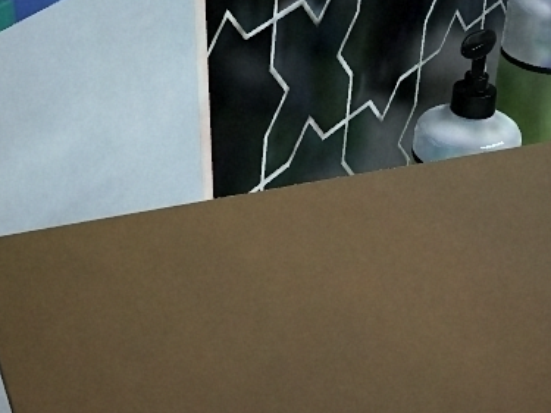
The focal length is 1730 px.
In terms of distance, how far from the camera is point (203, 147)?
87.9 centimetres

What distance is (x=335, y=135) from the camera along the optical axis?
1.089 meters

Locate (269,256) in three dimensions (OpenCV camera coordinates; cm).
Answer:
(-0.2, 2.0, 68.7)

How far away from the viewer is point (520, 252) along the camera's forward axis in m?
0.726

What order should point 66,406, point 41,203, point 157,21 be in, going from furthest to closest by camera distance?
point 157,21, point 41,203, point 66,406

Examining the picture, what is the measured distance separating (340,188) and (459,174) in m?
0.057

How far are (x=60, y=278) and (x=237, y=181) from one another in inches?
13.25

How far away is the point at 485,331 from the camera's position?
701mm

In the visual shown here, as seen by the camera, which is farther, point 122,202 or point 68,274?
point 122,202

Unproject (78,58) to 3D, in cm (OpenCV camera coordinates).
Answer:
(-8.7, -6.6, 76.5)

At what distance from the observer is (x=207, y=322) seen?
0.664 m

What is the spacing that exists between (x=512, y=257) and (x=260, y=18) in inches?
10.88

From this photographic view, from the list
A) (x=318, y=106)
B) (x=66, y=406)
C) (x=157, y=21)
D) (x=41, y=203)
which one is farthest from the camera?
(x=318, y=106)

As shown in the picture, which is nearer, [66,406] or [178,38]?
[66,406]

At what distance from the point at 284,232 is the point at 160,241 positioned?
5.2 cm

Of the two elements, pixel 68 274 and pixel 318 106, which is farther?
pixel 318 106

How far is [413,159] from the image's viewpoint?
1.081 meters

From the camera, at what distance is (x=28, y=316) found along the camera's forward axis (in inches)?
25.28

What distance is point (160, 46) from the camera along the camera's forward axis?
0.823 m

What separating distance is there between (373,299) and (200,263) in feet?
0.236

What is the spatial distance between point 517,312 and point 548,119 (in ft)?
1.465

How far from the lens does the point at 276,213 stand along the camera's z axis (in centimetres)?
69.8

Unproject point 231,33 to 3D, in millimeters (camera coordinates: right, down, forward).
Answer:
(-23, -92, 920)
